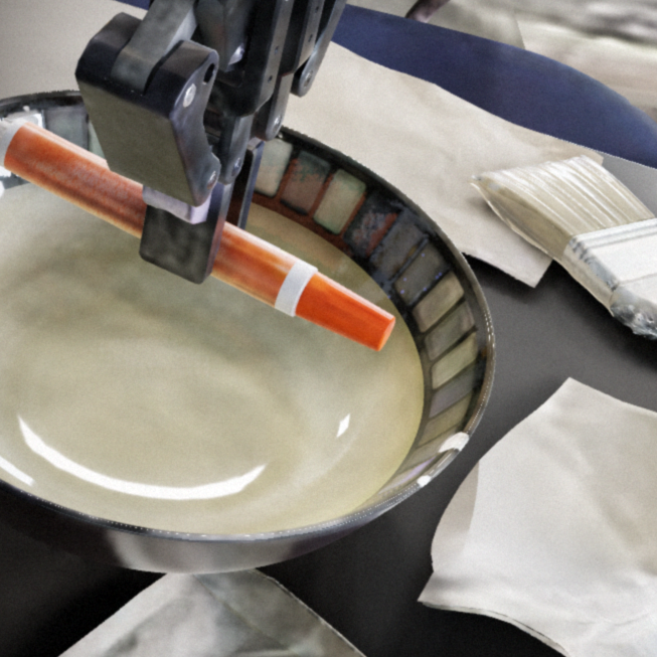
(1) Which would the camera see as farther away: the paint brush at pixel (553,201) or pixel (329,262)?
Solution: paint brush at pixel (553,201)
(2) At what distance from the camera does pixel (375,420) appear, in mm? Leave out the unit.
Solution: 561
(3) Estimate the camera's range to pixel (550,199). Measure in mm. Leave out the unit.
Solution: 692
